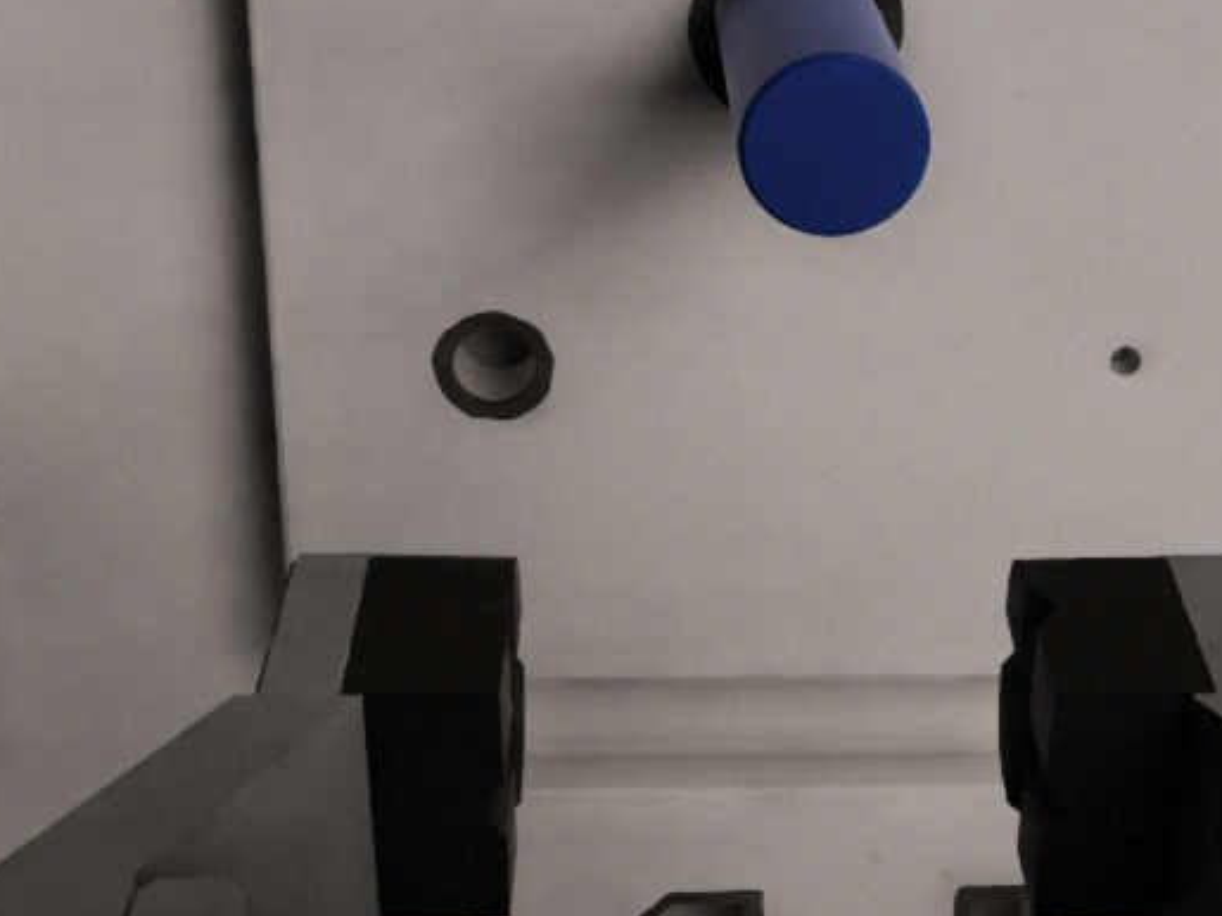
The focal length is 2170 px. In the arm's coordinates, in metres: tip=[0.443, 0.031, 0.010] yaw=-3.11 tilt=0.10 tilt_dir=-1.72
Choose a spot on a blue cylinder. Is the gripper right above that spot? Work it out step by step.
Blue cylinder: at (810, 115)
Where the gripper would land: (713, 214)
Offset right in the image ≈ 0.007 m
Offset up in the image ≈ 0.023 m
Image right, in the arm's axes = (cos(yaw), sin(yaw)) = (cos(-3.11), sin(-3.11)) = (-1.000, -0.032)
Image up, in the arm's axes = (-sin(yaw), cos(yaw)) = (0.032, -1.000)
Move = offset right · image right + offset up · image up = 0.007 · (-1.000, -0.032) + 0.023 · (0.032, -1.000) = (-0.006, -0.023) m
Target = tip + move = (0.443, 0.031) + (-0.006, -0.023) = (0.437, 0.008) m
Distance to move = √((-0.006)² + (-0.023)²) = 0.024 m
Lined up (within 0.02 m)? 0.024 ≥ 0.02, so no
